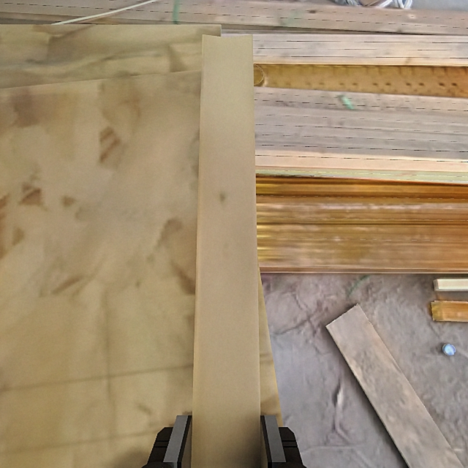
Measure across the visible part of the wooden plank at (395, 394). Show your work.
Actual size ≈ 10.7 cm
Edges: (374, 409), (410, 385)
Size in pixels = √((410 - 374)² + (409 - 385)²) = 43 px
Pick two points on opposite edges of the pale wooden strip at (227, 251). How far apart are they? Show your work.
Actual size ≈ 3.0 cm
Edges: (196, 251), (257, 251)
Size in pixels = 257 - 196 = 61 px
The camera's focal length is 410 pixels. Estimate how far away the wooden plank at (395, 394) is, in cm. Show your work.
Distance from the camera = focal length · actual size / size in pixels = 410 · 10.7 / 43 = 102.0 cm
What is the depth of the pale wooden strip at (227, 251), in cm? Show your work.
Distance from the camera = focal length · actual size / size in pixels = 410 · 3.0 / 61 = 20.2 cm
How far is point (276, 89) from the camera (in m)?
1.185
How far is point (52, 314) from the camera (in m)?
0.238
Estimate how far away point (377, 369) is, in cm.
100.4
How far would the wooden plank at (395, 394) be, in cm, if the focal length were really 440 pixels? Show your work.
Distance from the camera = focal length · actual size / size in pixels = 440 · 10.7 / 43 = 109.5 cm
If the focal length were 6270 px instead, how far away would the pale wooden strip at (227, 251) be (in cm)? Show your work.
Distance from the camera = focal length · actual size / size in pixels = 6270 · 3.0 / 61 = 308.4 cm
